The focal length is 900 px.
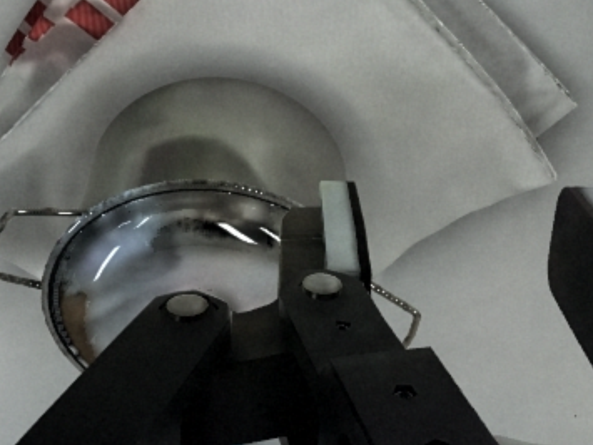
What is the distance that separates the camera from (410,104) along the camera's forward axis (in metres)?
0.292

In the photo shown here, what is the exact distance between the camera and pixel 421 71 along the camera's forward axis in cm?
28.5

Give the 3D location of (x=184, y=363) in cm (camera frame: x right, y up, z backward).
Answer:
(-1.3, -1.7, -10.7)

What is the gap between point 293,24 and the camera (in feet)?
0.906

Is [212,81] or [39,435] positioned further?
[212,81]

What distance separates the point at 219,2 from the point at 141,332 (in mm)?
178

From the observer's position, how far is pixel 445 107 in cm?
29.3

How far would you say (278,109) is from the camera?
0.281m

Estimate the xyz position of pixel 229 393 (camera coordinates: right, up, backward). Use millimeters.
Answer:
(-9, -22, -118)

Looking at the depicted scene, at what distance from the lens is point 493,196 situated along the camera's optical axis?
0.318 metres

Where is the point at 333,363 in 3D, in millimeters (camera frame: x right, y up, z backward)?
(4, -16, -100)

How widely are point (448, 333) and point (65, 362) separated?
0.168 meters

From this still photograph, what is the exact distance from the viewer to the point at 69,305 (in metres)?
0.255

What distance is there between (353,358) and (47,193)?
235mm

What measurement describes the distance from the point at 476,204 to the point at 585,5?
7.7cm

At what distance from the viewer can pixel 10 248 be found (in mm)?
330

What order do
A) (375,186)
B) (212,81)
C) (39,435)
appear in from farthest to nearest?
(375,186) > (212,81) > (39,435)

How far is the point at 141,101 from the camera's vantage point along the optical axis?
287 mm

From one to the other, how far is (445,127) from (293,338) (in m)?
0.194

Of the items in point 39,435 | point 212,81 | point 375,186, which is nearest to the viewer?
point 39,435

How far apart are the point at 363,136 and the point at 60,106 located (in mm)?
101

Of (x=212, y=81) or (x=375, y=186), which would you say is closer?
(x=212, y=81)
